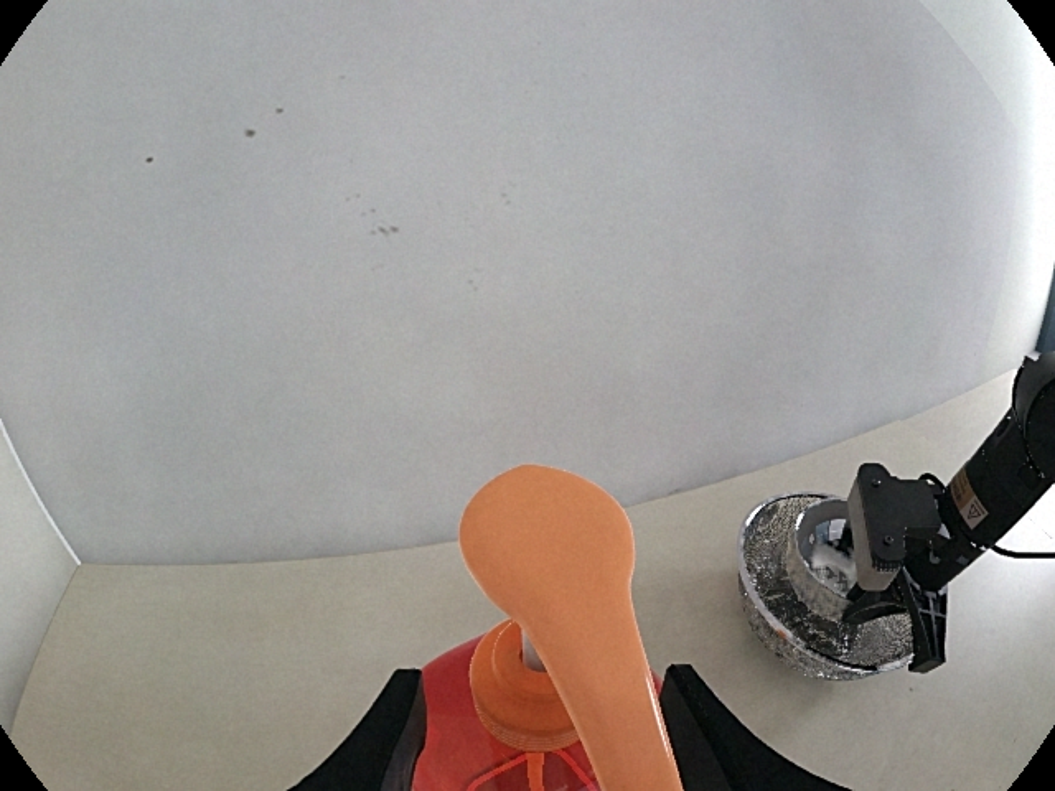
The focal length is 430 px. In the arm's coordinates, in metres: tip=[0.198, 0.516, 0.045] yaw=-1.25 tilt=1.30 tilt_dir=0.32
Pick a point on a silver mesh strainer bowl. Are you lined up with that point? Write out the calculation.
Silver mesh strainer bowl: pixel (772, 643)
Spot straight below the gripper: (543, 738)
Error right in the image ≈ 0.181 m
Error up in the image ≈ 0.086 m
Image right, in the arm's axes = (cos(yaw), sin(yaw)) = (cos(-1.25), sin(-1.25)) = (0.315, -0.949)
Image up, in the arm's axes = (-sin(yaw), cos(yaw)) = (0.949, 0.315)
Move = error right × image right + error up × image up = 0.181 × (0.315, -0.949) + 0.086 × (0.949, 0.315) = (0.139, -0.145) m
Goal = tip + move = (0.198, 0.516) + (0.139, -0.145) = (0.337, 0.371) m
Length of the move = √(0.139² + (-0.145)²) = 0.201 m
Lined up (within 0.02 m)? 0.201 ≥ 0.02, so no
